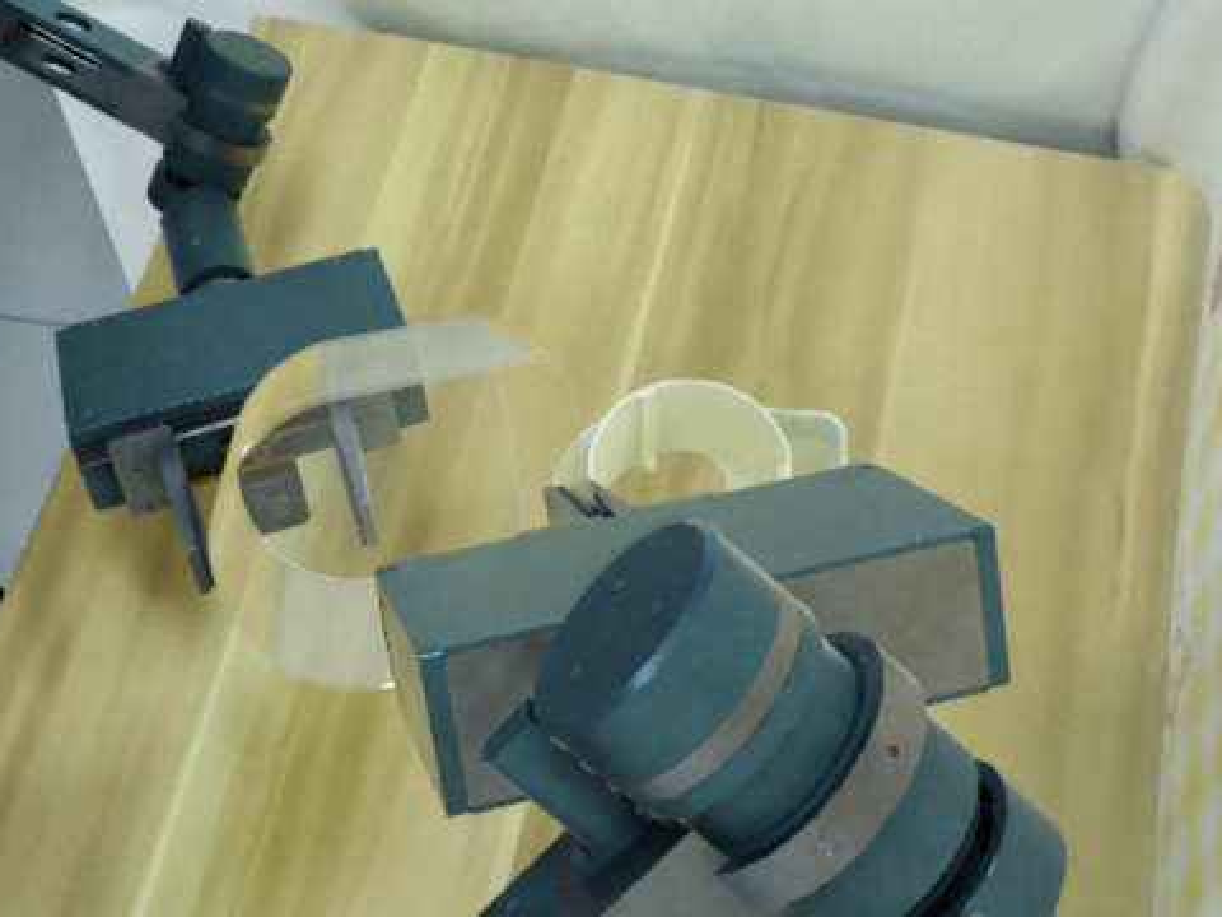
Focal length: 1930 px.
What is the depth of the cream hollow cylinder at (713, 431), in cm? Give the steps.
Real size ≈ 7.7 cm
Endpoints: (593, 435), (781, 429)
Apparent size = √((781 - 593)² + (435 - 429)²) = 188 px
Distance = focal length · real size / apparent size = 1930 · 7.7 / 188 = 79.0 cm
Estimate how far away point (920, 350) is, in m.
1.07
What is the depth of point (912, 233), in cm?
110.9
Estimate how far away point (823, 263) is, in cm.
110.1
